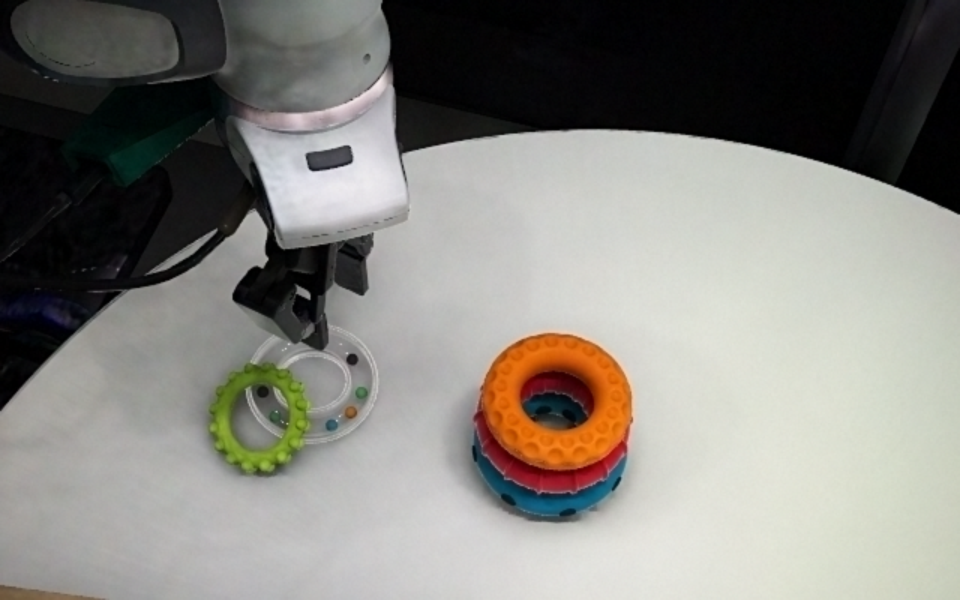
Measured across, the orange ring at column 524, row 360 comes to 0.087m.
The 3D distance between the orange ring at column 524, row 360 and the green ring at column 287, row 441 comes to 0.153m.
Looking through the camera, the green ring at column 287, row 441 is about 0.794m away.
